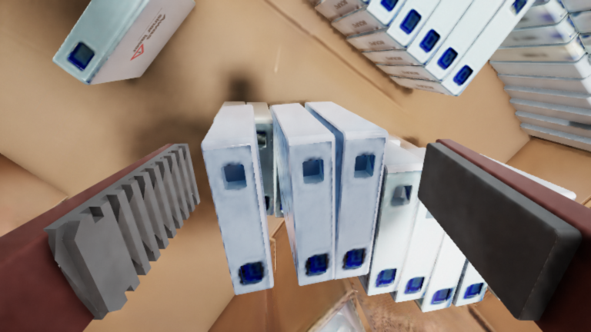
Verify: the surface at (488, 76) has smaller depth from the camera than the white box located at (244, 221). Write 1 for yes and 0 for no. 0
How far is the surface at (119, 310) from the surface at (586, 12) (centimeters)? 56.9
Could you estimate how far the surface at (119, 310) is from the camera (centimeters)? 33.9
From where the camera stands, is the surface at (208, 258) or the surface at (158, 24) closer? surface at (158, 24)
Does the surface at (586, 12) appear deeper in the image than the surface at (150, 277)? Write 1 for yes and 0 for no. 0
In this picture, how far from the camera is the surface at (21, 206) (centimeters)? 22.4
